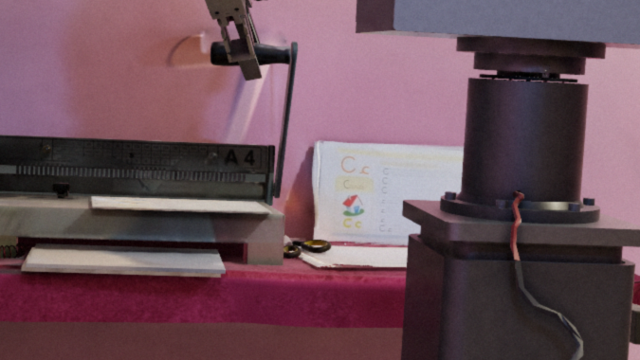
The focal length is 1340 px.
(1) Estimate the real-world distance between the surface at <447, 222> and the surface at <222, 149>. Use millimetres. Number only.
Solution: 744
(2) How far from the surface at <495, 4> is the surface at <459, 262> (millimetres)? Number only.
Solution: 205
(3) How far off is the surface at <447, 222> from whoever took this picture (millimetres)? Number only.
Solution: 1061
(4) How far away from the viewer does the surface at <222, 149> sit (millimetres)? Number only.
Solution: 1765
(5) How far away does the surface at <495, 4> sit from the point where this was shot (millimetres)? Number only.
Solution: 1046
